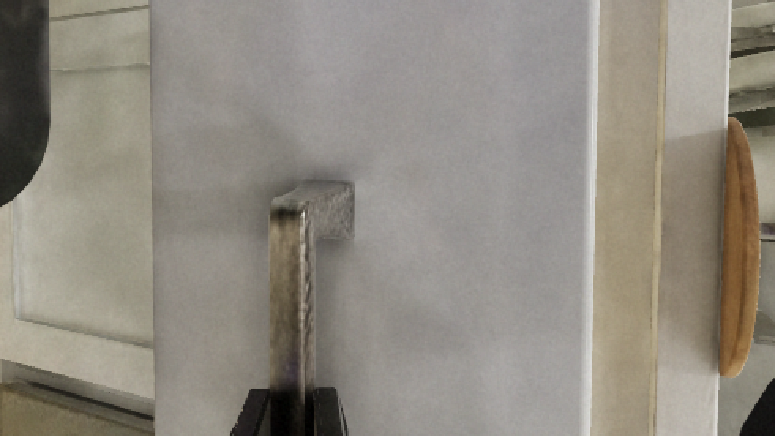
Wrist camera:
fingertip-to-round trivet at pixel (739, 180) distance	12.9 in
